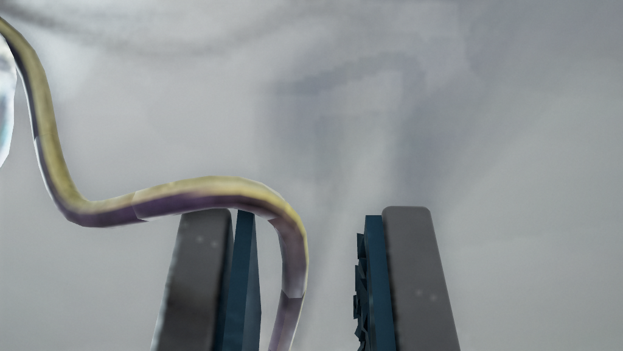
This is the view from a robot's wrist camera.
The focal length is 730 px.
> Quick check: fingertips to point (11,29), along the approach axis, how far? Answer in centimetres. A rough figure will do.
2 centimetres.
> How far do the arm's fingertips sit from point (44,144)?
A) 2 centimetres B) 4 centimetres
B
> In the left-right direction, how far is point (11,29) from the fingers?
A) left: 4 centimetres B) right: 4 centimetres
A
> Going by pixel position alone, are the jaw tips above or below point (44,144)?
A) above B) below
B
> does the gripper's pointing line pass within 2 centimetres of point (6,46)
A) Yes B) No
B
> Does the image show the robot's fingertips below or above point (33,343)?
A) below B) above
B
